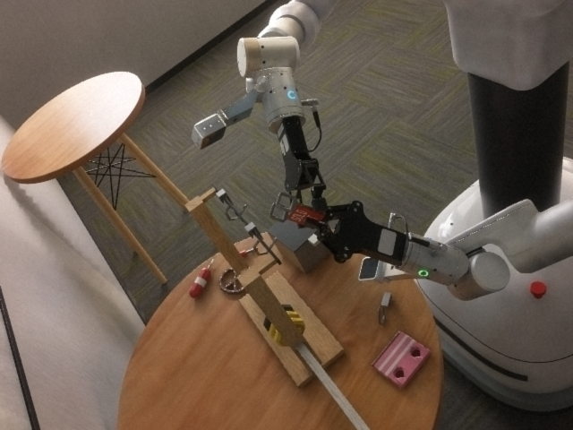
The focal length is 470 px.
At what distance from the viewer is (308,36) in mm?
890

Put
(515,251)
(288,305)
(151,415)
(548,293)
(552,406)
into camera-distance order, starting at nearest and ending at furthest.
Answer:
(515,251), (288,305), (151,415), (548,293), (552,406)

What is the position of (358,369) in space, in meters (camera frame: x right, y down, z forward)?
(0.117, 0.250, 0.767)

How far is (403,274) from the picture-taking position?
73.4 cm

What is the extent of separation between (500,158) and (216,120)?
0.603m

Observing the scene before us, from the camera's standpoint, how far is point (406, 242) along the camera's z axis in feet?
2.215

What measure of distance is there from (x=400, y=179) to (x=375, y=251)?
1.455m

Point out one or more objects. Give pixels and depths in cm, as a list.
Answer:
- red rounded cylinder [205,274]: 99.7 cm
- pretzel [233,291]: 95.6 cm
- sign [298,216]: 67.1 cm
- stand [326,346]: 80.0 cm
- pink striped slab [389,357]: 75.2 cm
- pole [326,380]: 67.5 cm

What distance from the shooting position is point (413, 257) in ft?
2.168

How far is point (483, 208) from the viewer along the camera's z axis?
1147 millimetres

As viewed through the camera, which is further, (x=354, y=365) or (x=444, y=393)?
(x=444, y=393)

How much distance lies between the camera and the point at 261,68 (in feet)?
2.357

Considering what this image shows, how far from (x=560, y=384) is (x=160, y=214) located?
1924mm

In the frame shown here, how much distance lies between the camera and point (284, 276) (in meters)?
0.945

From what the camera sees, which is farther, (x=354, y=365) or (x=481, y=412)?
(x=481, y=412)

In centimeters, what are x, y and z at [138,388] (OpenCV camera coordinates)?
(-28.0, 32.7, 89.5)

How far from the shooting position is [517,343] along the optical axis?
1.135m

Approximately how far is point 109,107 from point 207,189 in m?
0.833
